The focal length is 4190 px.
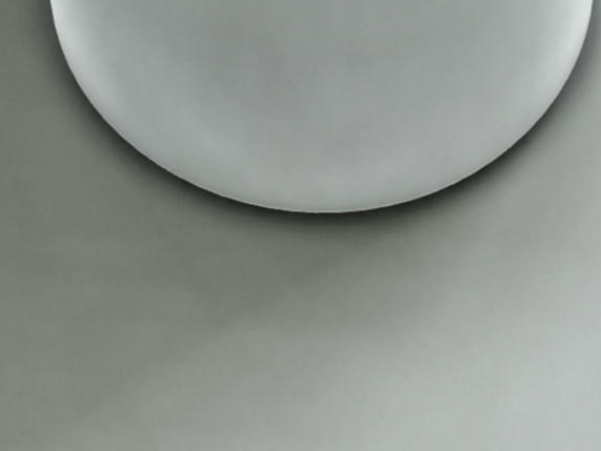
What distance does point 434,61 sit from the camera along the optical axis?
1.920 feet

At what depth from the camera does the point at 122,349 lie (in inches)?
24.63

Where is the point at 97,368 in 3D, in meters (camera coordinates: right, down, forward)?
(-0.030, 0.021, 0.625)

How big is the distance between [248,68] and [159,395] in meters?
0.06

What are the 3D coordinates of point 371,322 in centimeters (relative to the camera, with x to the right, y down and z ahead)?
(1.1, 1.4, 62.7)

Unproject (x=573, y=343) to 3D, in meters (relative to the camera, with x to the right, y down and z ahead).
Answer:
(0.041, 0.018, 0.624)

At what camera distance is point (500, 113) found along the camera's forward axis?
2.028 feet

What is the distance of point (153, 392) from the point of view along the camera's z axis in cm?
62.3

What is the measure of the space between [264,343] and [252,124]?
0.131ft

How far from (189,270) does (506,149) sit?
0.170 feet

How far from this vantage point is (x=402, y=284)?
2.063 feet

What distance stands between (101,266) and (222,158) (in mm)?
28

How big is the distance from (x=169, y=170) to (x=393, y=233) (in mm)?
35

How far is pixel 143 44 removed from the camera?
0.59 metres

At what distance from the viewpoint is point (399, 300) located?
2.060ft

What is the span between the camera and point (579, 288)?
628mm

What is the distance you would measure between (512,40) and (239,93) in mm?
40

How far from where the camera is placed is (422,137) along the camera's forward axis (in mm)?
610
